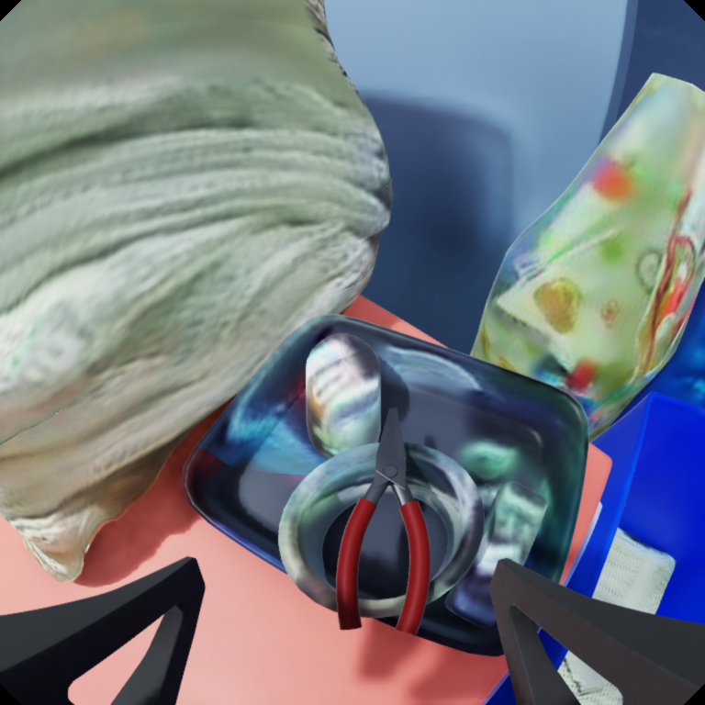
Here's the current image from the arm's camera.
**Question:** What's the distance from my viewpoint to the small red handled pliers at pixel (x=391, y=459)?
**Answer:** 14.8 centimetres.

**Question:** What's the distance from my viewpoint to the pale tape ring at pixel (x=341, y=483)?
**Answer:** 16.4 centimetres.

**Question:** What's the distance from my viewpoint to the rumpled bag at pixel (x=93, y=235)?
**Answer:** 11.2 centimetres.

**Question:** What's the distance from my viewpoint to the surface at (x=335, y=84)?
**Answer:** 17.8 centimetres.

